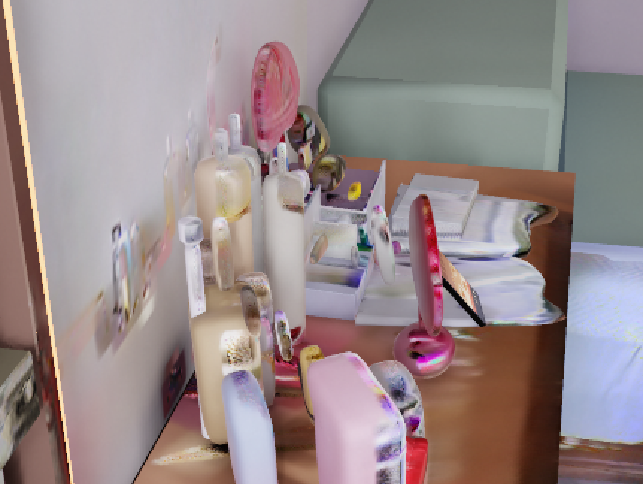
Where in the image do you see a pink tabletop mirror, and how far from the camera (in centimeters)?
[419,350], 166.1 centimeters

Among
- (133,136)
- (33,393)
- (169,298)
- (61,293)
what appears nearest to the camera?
(33,393)

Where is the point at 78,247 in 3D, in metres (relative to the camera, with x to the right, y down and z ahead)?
(-0.262, 0.006, 1.267)

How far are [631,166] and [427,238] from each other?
163.9 cm

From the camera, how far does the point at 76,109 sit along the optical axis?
1236 millimetres

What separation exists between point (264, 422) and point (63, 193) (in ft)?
1.128

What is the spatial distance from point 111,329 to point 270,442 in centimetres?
23.5

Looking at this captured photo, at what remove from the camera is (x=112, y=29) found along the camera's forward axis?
1320 millimetres

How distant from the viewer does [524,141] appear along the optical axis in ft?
7.682

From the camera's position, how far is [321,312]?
5.984 ft

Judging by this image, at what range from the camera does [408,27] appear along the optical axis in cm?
268.9

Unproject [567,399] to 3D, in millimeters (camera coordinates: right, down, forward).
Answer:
(504, 322, 2371)

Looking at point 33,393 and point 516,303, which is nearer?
point 33,393

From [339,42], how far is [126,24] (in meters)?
1.453

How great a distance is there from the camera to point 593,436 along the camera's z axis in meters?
2.397

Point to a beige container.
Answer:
(218,332)

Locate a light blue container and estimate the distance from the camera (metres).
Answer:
(257,483), 1.349 metres

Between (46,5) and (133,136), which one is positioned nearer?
(46,5)

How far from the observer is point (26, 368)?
1.015 metres

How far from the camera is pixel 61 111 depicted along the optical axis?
1.197 meters
